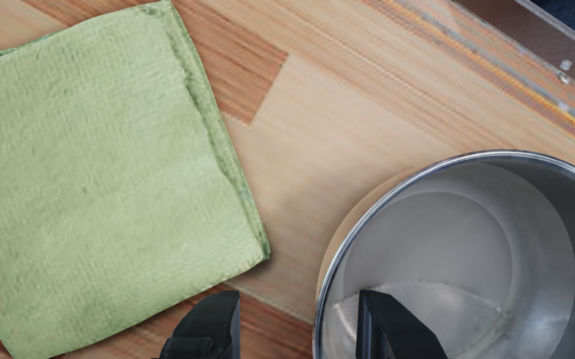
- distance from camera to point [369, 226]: 218mm
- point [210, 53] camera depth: 197mm
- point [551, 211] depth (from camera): 211mm
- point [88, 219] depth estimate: 194mm
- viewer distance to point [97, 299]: 199mm
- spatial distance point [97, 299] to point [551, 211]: 178mm
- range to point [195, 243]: 203mm
